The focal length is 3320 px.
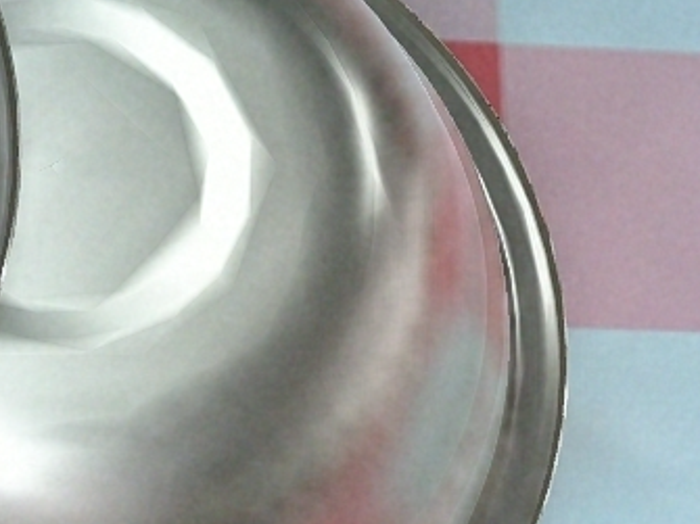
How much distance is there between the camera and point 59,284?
36.5cm

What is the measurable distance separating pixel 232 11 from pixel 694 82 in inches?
3.23

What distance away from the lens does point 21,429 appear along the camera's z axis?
1.171 ft

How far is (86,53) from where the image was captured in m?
0.377

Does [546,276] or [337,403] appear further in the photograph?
[546,276]

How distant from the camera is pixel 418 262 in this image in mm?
377

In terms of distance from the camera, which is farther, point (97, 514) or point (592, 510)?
point (592, 510)

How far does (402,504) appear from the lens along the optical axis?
0.384 m

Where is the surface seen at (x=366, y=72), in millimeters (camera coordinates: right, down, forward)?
(2, -22, 384)

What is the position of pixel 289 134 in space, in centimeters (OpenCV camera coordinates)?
(-0.7, -1.4, 37.6)

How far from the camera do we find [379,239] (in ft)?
1.227

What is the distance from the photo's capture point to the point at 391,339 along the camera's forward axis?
373mm

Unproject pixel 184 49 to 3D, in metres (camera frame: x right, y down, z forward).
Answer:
(-0.019, -0.024, 0.379)

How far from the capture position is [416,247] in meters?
0.378

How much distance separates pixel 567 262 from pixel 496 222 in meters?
0.011

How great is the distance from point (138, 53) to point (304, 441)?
0.049 m

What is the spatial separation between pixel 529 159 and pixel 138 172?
75 mm

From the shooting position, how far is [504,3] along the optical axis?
0.440 m

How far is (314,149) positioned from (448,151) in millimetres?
24

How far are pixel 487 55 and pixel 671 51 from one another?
2.5cm
